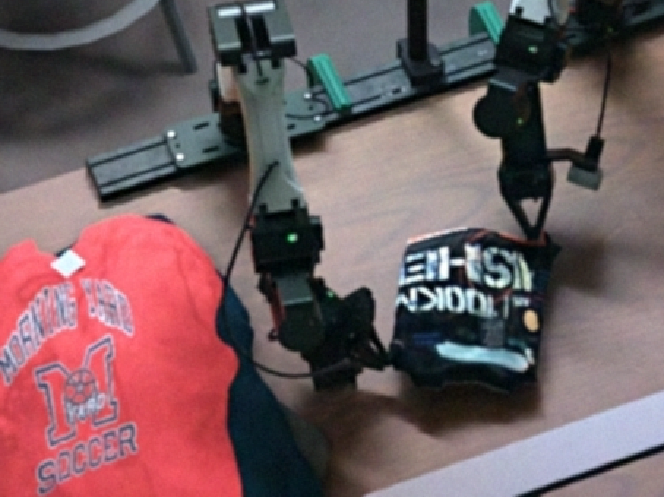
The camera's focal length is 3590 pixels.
Operator: Give me the width of the folded black shirt located at x=489, y=278, please. Answer in meters.
Robot: 0.18 meters.
Operator: Length of the straight line joining the folded black shirt located at x=489, y=278 and the grey cloth located at x=315, y=446? Answer in meters.
Robot: 0.30 meters.
